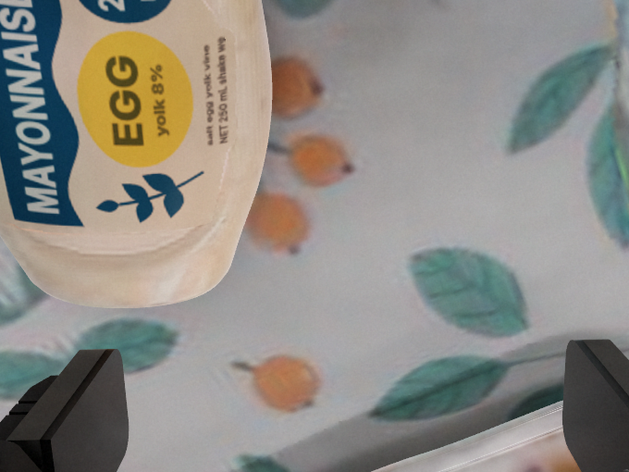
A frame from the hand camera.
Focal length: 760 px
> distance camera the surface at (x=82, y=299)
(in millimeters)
about 187 millimeters
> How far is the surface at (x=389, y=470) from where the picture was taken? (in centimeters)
about 25.4 centimeters
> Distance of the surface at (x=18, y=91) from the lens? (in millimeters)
about 157 millimeters
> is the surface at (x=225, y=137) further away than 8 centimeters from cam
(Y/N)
Y
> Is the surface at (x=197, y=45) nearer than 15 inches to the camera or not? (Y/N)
Y
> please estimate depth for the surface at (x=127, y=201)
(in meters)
about 0.170 meters
